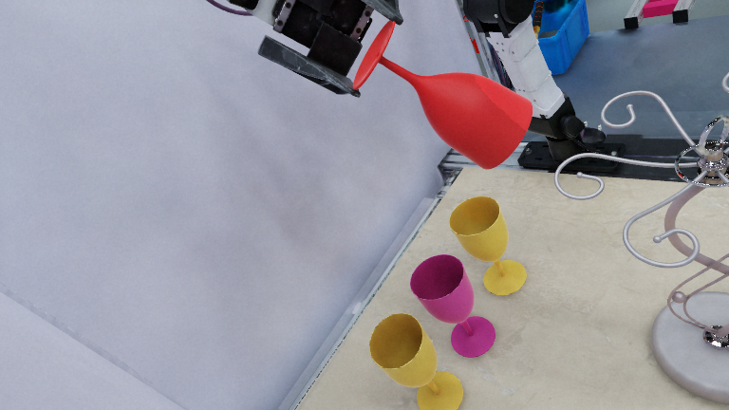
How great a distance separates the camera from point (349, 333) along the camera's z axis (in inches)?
35.14

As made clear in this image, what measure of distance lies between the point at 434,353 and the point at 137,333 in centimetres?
43.1

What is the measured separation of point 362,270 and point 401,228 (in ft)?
0.485

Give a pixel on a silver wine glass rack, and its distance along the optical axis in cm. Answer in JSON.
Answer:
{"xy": [694, 356], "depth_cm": 57.3}

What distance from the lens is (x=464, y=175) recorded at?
1066mm

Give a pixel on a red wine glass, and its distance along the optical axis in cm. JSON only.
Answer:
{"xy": [474, 110], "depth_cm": 44.4}

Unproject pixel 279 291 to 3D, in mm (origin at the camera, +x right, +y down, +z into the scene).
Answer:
(-156, 160, 844)

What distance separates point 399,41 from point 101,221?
2.218 feet

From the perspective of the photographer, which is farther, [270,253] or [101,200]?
[270,253]

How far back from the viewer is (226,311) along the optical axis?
2.529ft

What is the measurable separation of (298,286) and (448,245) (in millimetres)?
311

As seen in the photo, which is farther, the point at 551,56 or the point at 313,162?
the point at 551,56

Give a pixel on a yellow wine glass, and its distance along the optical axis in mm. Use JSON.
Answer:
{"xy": [469, 219], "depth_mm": 773}

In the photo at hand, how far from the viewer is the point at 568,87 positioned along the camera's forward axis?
3.662 feet

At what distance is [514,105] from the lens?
45.6cm

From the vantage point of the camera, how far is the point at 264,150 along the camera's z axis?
782 mm

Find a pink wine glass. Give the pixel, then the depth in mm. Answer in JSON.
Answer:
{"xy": [446, 291], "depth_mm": 734}

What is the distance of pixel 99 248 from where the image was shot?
2.034 ft

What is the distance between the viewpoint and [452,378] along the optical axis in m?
0.725

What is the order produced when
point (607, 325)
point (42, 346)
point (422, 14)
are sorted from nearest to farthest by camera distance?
1. point (42, 346)
2. point (607, 325)
3. point (422, 14)

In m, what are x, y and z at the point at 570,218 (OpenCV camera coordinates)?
(0.377, 0.025, 0.838)
